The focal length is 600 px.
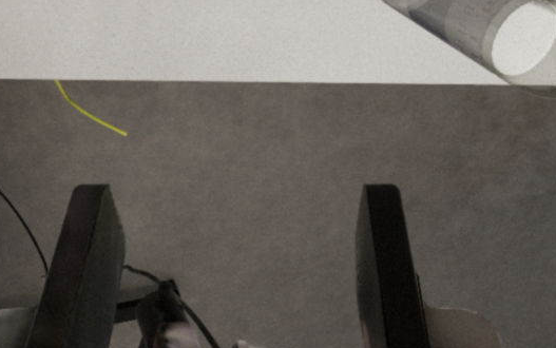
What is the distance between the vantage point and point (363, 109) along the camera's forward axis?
6.074ft

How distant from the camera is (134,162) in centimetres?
165.7

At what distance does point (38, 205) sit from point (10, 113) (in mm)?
288

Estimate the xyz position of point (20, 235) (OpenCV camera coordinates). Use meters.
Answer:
(-0.715, 0.171, 1.652)

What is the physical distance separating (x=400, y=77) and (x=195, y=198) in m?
1.174

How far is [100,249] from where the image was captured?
11.1cm

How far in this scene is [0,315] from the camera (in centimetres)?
9.9

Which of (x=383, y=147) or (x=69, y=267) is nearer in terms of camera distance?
(x=69, y=267)

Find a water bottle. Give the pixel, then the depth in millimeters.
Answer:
(481, 10), 483 millimeters

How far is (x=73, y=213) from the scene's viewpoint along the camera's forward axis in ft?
0.360

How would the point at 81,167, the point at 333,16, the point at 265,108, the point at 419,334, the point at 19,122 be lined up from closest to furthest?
the point at 419,334
the point at 333,16
the point at 19,122
the point at 81,167
the point at 265,108

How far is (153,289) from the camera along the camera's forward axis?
194.7cm

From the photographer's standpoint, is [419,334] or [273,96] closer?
[419,334]

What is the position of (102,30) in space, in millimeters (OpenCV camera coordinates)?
(-164, -135, 555)

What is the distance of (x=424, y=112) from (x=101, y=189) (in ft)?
6.301

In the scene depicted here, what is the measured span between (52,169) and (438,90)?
119.5 cm

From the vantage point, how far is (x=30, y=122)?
1.483m

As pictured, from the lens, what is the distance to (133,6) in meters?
0.554
